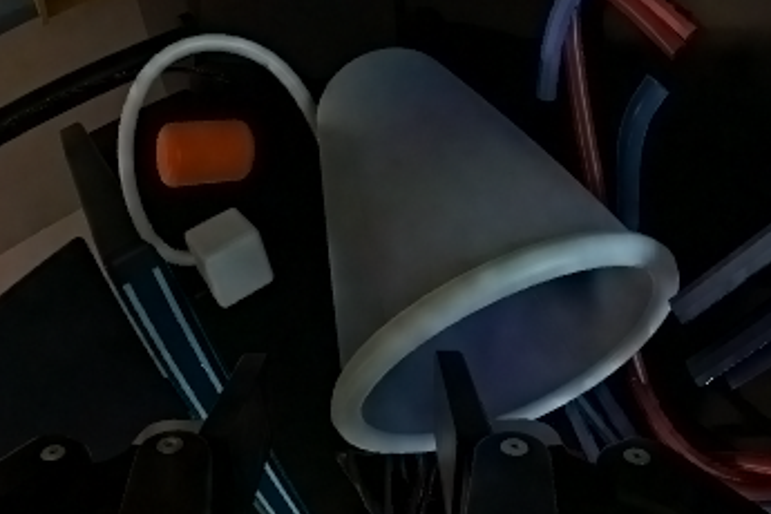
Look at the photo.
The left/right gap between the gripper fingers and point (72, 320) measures 13 centimetres left.
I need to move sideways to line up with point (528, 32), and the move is 5 centimetres right.
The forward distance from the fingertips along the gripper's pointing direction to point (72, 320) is 9 centimetres.
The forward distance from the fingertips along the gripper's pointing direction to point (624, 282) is 1 centimetre.
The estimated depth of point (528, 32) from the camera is 14 centimetres.
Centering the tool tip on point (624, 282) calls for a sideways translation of 7 centimetres right.
